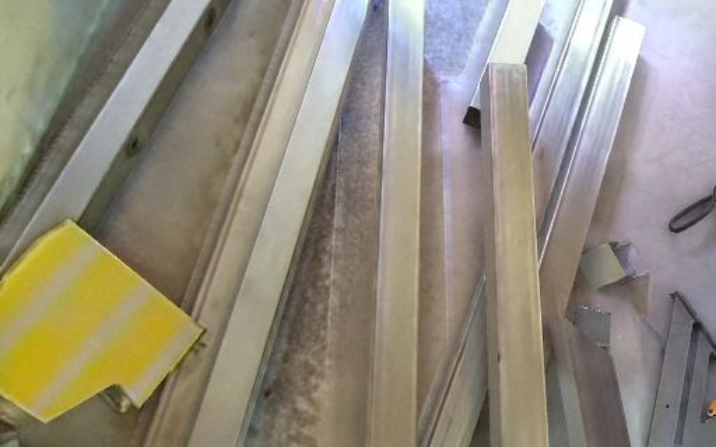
1. how far the metal stud at (x=602, y=405) from the steel tube at (x=126, y=138)
(Unit: cm)
I get 64.4cm.
2. Tell me how much more distant the metal speed square at (x=673, y=390) is than the metal stud at (x=602, y=405). (Unit: cm)
By about 9.0cm.
3. hey which is further back, the spot at (x=541, y=38) or the steel tube at (x=126, y=138)
The spot at (x=541, y=38) is the farther one.
4. depth of the spot at (x=381, y=355)
(Unit: cm)
Estimated at 59.3cm.
